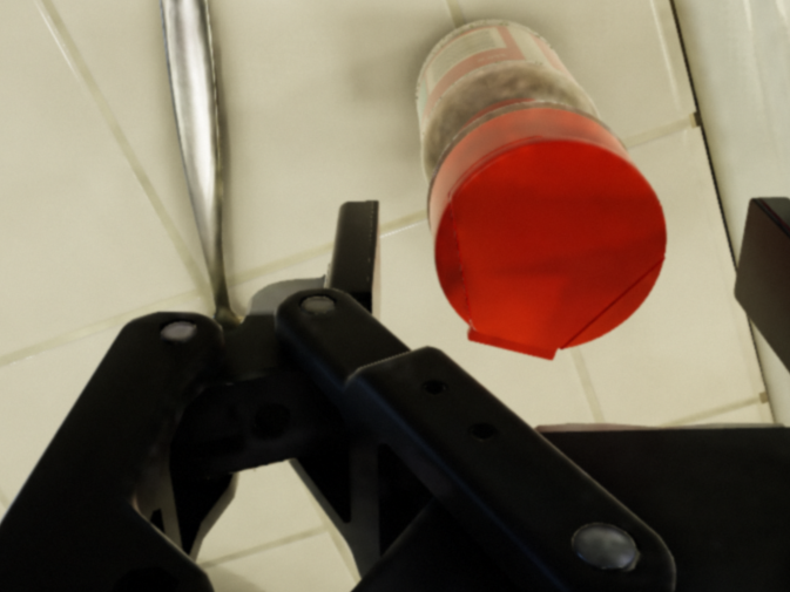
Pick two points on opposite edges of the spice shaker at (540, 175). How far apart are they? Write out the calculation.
Physical size ≈ 4.3 cm
Edge pixels: (431, 235), (617, 134)
Size in the image = sqrt((617 - 431)^2 + (235 - 134)^2) = 212 px
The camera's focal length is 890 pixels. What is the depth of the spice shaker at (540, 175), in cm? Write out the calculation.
Depth = focal length * physical size / size in the image = 890 * 4.3 / 212 = 18.1 cm
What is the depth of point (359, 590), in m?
0.082
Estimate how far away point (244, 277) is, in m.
0.299
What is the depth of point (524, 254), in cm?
16.6
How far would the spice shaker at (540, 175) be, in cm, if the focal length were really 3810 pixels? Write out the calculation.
Depth = focal length * physical size / size in the image = 3810 * 4.3 / 212 = 77.3 cm
